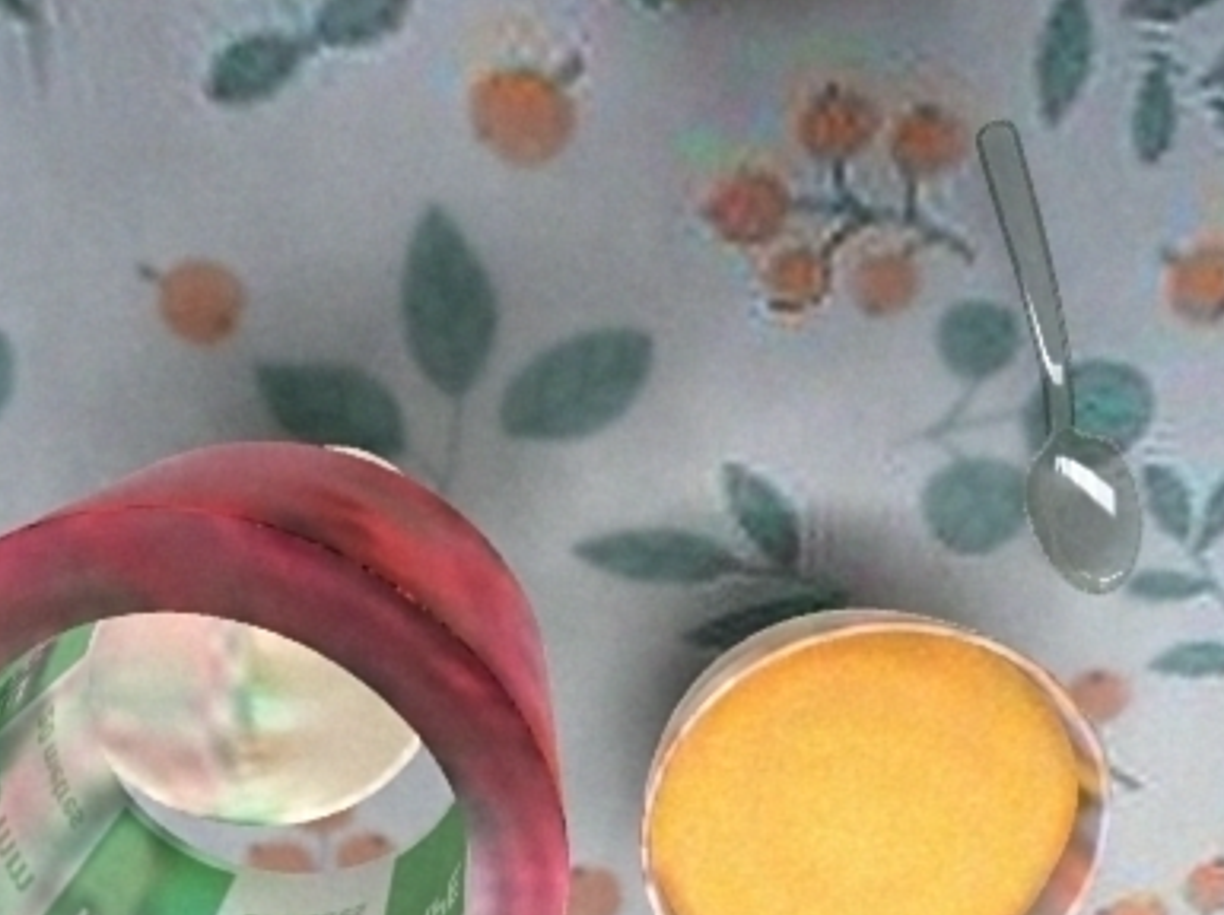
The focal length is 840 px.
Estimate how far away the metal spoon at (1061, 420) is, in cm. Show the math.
Real span ≈ 13.4 cm
Edges: (987, 124), (1105, 593)
Span in the image = √((1105 − 987)² + (593 − 124)²) = 484 px
Distance = focal length × real span / span in the image = 840 × 13.4 / 484 = 23.3 cm
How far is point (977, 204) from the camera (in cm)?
22.2
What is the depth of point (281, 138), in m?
0.22
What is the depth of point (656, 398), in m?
0.23
